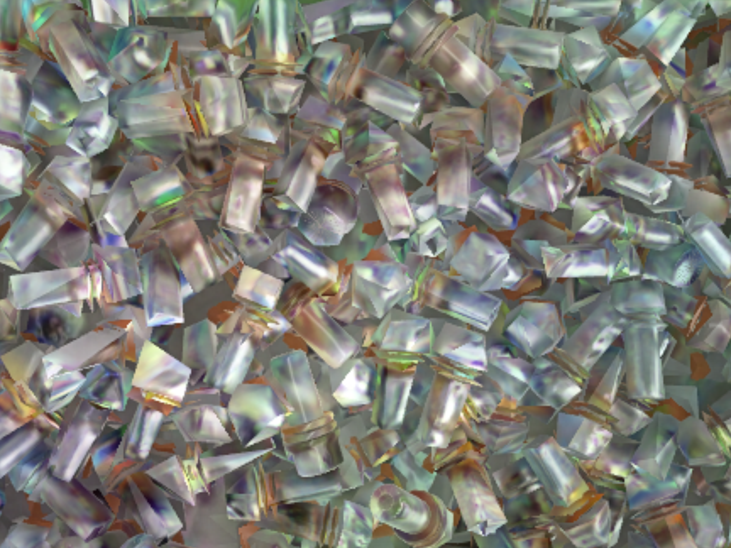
Operator: What is the distance between the camera and the spot at (164,178)?
Robot: About 19.7 cm.
Operator: Depth estimate for the spot at (488,447), please.
Robot: About 23.3 cm.
Operator: The spot at (269,515) is less than 10 cm from camera, true?
Robot: No.
Operator: I want to know how far the spot at (280,449) is from the camera.
Robot: About 22.6 cm.
Operator: Please tell me the depth of the spot at (566,129) as seen from the camera.
Robot: About 22.0 cm.
Operator: Find the real distance, not the image one, between the spot at (300,181) and the spot at (488,447).
Robot: About 9.0 cm.
